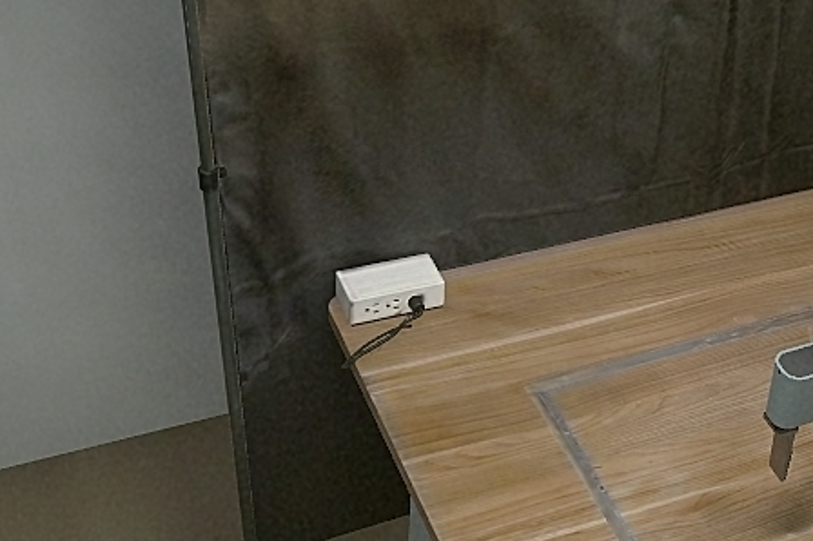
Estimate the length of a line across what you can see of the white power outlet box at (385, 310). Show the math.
Actual size ≈ 14.1 cm
Endpoints: (348, 318), (444, 299)
Size in the image = √((444 − 348)² + (318 − 299)²) = 98 px
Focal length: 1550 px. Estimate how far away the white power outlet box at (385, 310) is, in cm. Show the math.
Depth = focal length × actual size ÷ size in the image = 1550 × 14.1 ÷ 98 = 223.0 cm
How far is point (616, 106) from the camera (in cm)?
227.0
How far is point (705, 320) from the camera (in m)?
2.28
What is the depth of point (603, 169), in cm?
233.0
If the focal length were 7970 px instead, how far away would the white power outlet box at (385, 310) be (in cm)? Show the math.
Depth = focal length × actual size ÷ size in the image = 7970 × 14.1 ÷ 98 = 1146.7 cm
